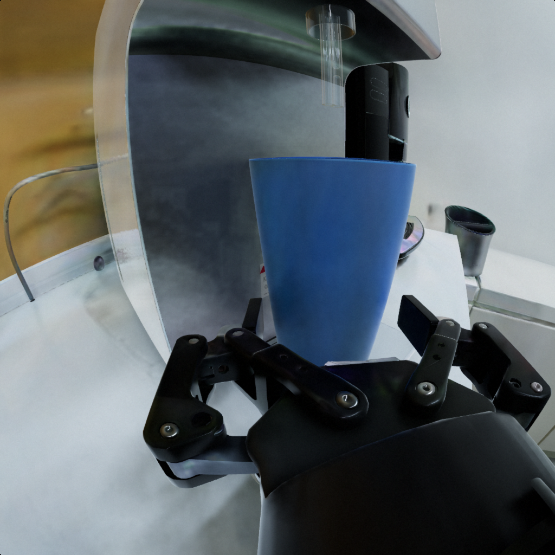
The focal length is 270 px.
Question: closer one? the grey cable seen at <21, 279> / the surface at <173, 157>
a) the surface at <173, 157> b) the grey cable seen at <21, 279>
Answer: a

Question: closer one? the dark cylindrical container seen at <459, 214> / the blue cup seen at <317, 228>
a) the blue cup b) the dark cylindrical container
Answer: a

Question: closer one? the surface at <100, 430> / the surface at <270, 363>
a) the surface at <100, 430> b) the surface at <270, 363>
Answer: b

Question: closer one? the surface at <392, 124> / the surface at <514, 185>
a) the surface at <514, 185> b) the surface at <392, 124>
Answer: b

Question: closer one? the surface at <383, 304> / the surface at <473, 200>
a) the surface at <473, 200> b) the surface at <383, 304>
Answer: b

